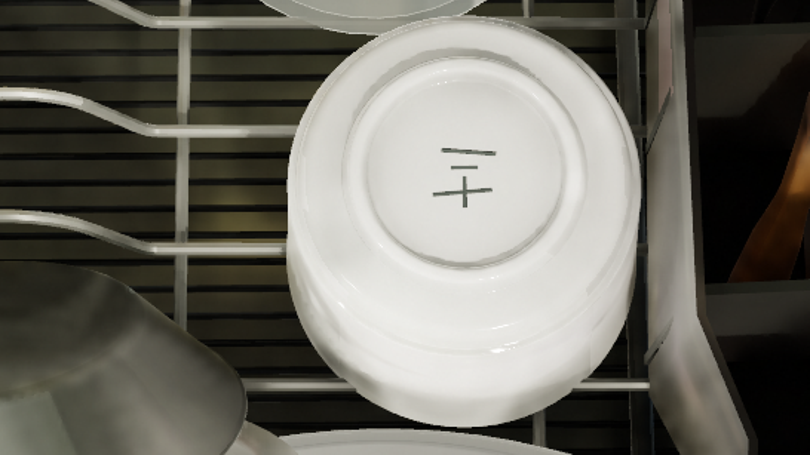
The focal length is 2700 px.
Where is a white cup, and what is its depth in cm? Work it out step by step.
Location: (429, 196)
Edges: (287, 217), (637, 225)
Size in the image = √((637 − 287)² + (225 − 217)²) = 350 px
Real size ≈ 7.7 cm
Depth = focal length × real size / size in the image = 2700 × 7.7 / 350 = 59.4 cm
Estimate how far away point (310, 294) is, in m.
0.615
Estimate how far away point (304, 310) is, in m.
0.642
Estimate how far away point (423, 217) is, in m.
0.587
